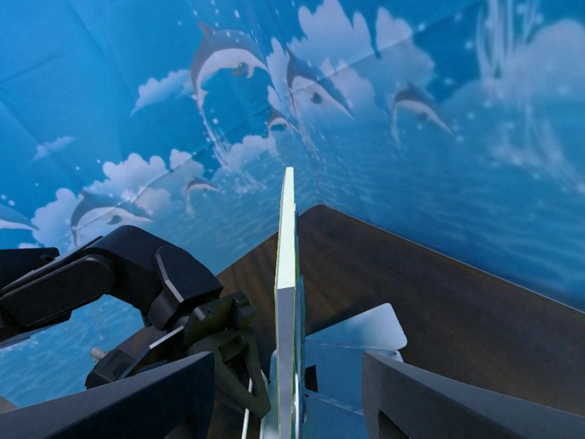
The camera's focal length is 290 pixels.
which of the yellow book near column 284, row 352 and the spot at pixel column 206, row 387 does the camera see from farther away The yellow book near column 284, row 352.
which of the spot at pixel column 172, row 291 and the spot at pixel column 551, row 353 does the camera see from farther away The spot at pixel column 172, row 291.
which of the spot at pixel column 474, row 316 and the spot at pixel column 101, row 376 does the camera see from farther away The spot at pixel column 474, row 316.
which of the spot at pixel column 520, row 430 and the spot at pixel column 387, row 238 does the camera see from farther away The spot at pixel column 387, row 238.
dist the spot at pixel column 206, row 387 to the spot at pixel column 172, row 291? About 236 mm, straight-line.
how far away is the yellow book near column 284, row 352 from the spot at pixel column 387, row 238 Roughly 370 mm.
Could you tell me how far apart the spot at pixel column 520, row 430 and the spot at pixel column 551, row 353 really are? Around 271 mm.
